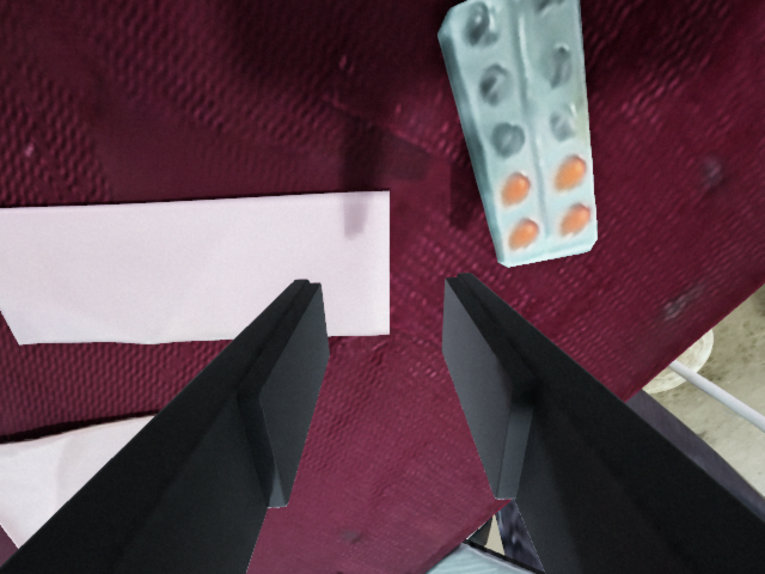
How far is the blister pack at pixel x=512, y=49 from where the picture was taken?
approx. 9 cm
Which is nearer to the fingertips of the gripper, the spot at pixel x=485, y=50 or the spot at pixel x=360, y=129?
the spot at pixel x=360, y=129
Quick one: is the blister pack leftward of the tool tip? (yes/no)
no
Estimate how much forward motion is left before the fingertips draw even with the spot at pixel x=390, y=48.
approx. 4 cm
How much should the claw move across and up or down to aim at the spot at pixel x=390, y=48?
right by 0 cm and up by 7 cm
